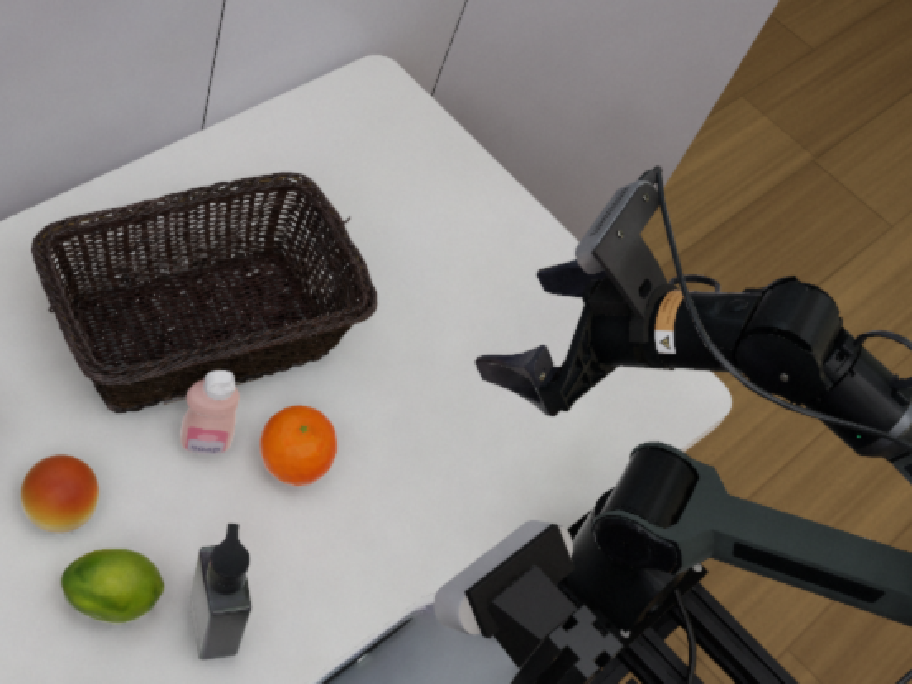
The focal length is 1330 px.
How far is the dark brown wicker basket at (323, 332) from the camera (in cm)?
130.0
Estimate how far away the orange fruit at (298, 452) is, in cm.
123.0
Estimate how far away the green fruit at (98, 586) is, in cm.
110.0
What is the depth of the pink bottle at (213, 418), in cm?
125.2
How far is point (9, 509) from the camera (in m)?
1.188
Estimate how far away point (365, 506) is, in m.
1.258
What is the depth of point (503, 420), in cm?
134.5
